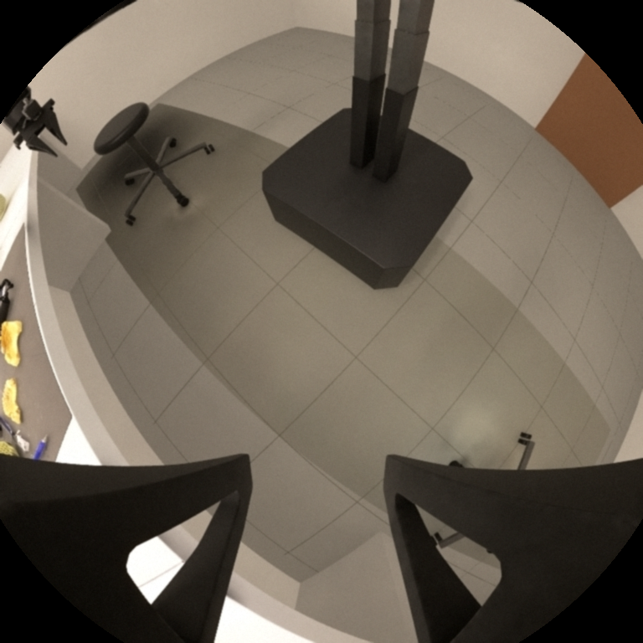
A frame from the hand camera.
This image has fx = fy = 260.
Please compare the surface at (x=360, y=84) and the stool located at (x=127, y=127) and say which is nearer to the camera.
The surface at (x=360, y=84), I think.
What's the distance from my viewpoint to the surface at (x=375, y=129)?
62.8 centimetres.
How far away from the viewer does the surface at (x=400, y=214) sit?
The camera is 73.3 centimetres from the surface at (x=400, y=214).
